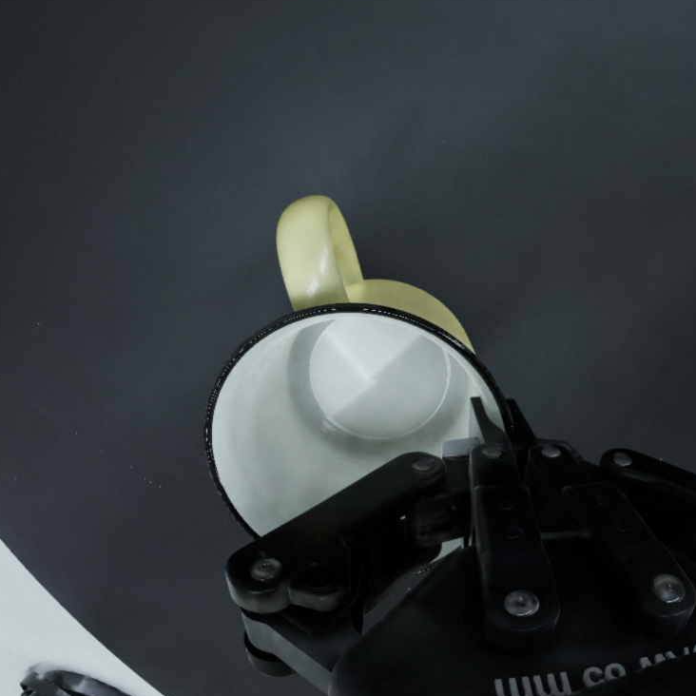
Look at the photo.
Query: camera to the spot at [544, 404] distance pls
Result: 27.0 centimeters
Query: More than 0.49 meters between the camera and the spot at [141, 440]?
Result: no
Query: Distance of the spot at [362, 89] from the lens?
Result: 23.0 centimeters
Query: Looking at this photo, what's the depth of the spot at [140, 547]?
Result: 32.7 centimeters
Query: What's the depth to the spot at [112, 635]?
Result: 36.7 centimeters
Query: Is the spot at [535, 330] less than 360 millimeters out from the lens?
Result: yes
